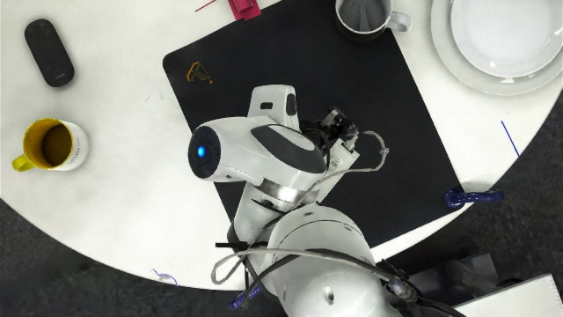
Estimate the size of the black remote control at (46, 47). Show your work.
True size ≈ 12.0 cm
Opposite edges: (33, 21), (65, 84)
Size in the image = √((65 − 33)² + (84 − 21)²) = 71 px
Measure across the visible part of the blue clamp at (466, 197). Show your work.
True size ≈ 9.6 cm
Opposite edges: (443, 197), (503, 199)
Size in the image = √((503 − 443)² + (199 − 197)²) = 60 px
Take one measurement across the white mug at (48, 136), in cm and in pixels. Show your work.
True size ≈ 8.6 cm
Opposite edges: (48, 118), (50, 169)
Size in the image = √((50 − 48)² + (169 − 118)²) = 51 px
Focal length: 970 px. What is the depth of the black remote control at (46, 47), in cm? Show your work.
Depth = focal length × true size / size in the image = 970 × 12.0 / 71 = 163.9 cm
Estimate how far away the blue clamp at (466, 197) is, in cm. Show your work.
Depth = focal length × true size / size in the image = 970 × 9.6 / 60 = 155.2 cm
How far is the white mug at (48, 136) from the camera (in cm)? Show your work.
Depth = focal length × true size / size in the image = 970 × 8.6 / 51 = 163.6 cm
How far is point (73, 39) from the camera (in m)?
1.64
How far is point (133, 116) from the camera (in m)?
1.63
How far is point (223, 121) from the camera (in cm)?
128.2
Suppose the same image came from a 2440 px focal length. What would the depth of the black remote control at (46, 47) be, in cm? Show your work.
Depth = focal length × true size / size in the image = 2440 × 12.0 / 71 = 412.4 cm
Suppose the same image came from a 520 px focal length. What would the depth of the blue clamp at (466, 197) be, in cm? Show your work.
Depth = focal length × true size / size in the image = 520 × 9.6 / 60 = 83.2 cm
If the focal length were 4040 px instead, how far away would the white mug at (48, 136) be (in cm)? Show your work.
Depth = focal length × true size / size in the image = 4040 × 8.6 / 51 = 681.3 cm
